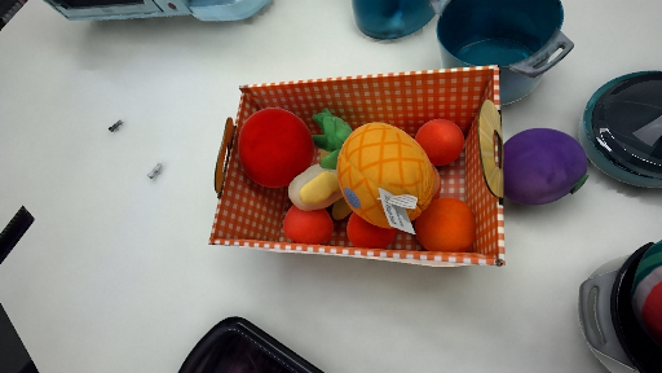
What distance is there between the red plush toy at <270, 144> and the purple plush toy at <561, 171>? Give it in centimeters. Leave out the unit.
25.9

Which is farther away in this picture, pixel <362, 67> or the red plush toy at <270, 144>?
pixel <362, 67>

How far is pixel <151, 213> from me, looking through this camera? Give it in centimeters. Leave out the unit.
51.3

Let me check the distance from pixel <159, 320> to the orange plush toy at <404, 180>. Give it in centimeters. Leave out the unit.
35.8

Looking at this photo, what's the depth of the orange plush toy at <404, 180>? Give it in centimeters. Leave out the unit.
28.7

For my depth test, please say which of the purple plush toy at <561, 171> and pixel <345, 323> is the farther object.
pixel <345, 323>

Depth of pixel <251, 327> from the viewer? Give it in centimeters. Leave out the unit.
37.8

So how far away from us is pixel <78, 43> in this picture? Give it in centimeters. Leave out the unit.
73.3

